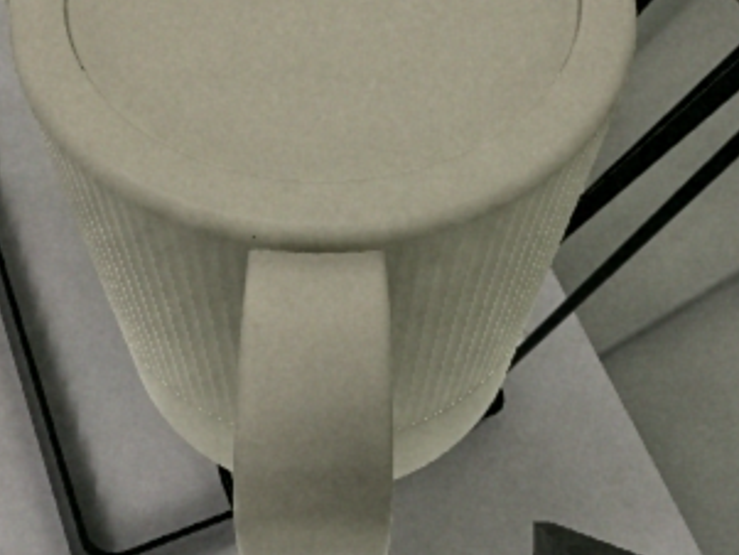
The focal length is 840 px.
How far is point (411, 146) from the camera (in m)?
0.095
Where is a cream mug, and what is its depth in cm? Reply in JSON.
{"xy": [246, 79], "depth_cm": 10.1}
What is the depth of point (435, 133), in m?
0.096
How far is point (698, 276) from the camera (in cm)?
27.0
